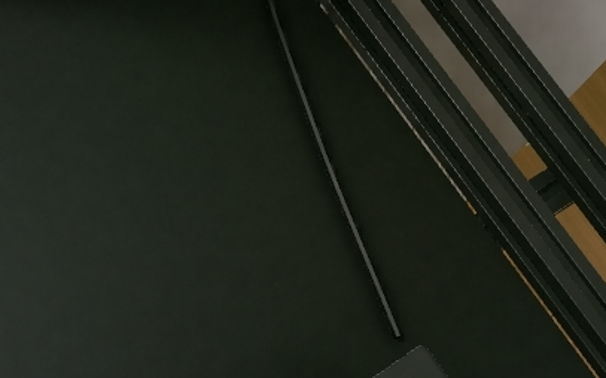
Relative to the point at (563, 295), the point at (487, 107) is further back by 74.6 centimeters.
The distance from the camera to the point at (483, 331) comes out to 74.3 centimeters.
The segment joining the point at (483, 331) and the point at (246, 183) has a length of 18.0 centimeters.
